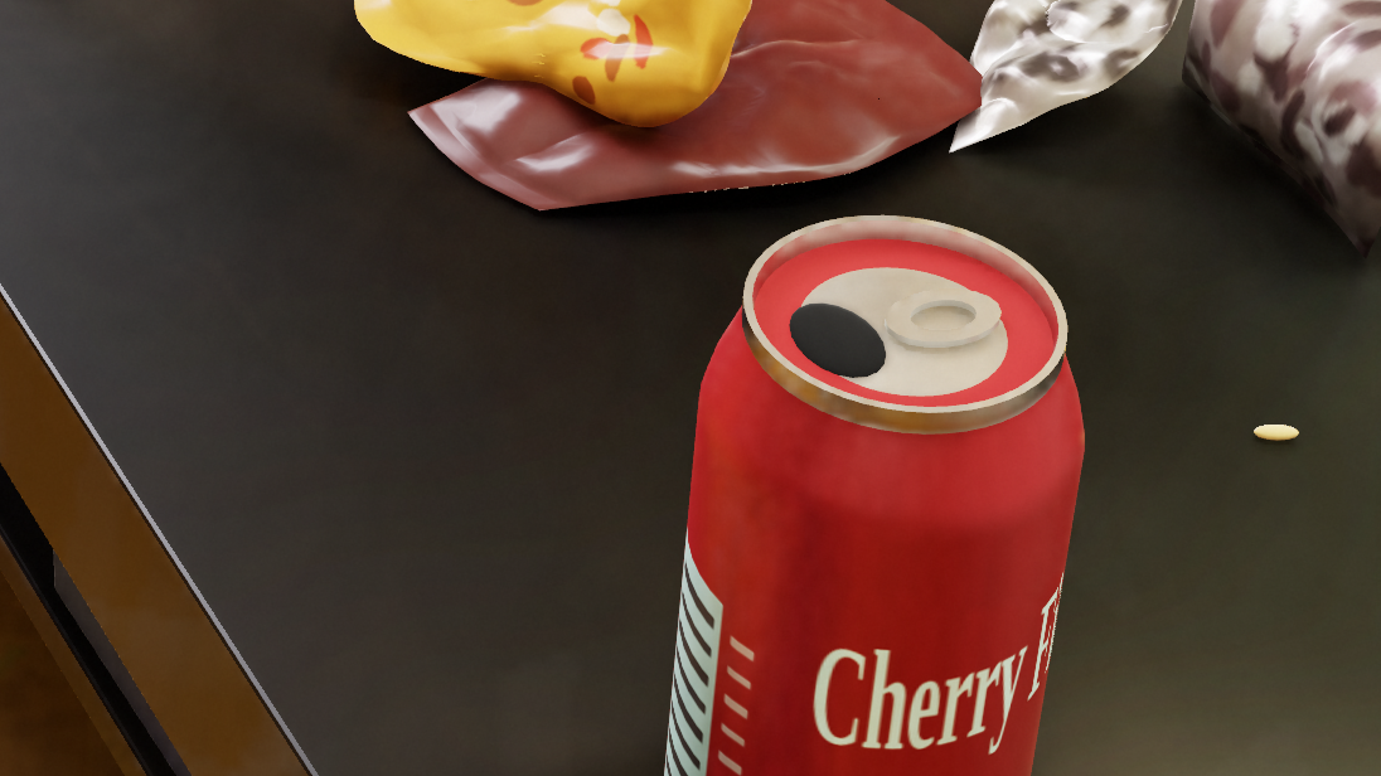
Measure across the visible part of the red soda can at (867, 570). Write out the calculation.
True size ≈ 6.5 cm
Edges: (684, 554), (1062, 589)
Apparent size = √((1062 − 684)² + (589 − 554)²) = 380 px
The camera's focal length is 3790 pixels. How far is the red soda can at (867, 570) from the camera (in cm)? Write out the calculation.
Depth = focal length × true size ÷ apparent size = 3790 × 6.5 ÷ 380 = 64.8 cm
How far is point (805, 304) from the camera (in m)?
0.640
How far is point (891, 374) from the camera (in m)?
0.625
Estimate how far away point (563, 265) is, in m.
0.844
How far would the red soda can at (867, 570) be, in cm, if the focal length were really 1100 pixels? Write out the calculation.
Depth = focal length × true size ÷ apparent size = 1100 × 6.5 ÷ 380 = 18.8 cm
